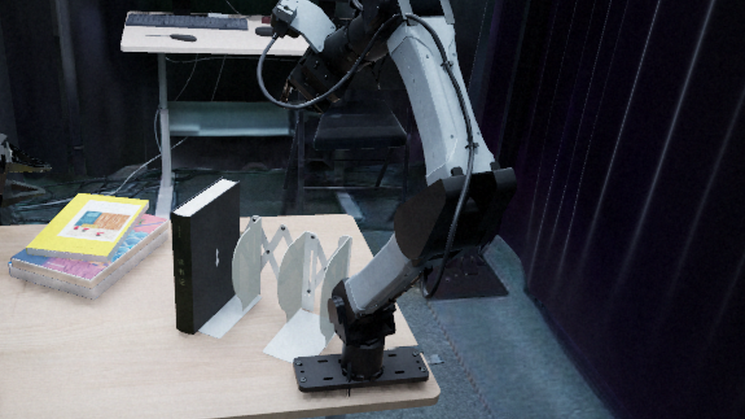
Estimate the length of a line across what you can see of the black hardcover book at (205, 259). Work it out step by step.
True size ≈ 22.5 cm
Edges: (205, 188), (205, 324)
Apparent size = 324 − 188 = 136 px
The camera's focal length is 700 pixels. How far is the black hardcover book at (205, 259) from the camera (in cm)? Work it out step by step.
Depth = focal length × true size ÷ apparent size = 700 × 22.5 ÷ 136 = 115.8 cm
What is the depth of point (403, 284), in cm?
88.6
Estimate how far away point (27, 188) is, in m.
1.30
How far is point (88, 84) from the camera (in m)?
2.99
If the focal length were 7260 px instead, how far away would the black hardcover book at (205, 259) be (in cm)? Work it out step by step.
Depth = focal length × true size ÷ apparent size = 7260 × 22.5 ÷ 136 = 1201.1 cm
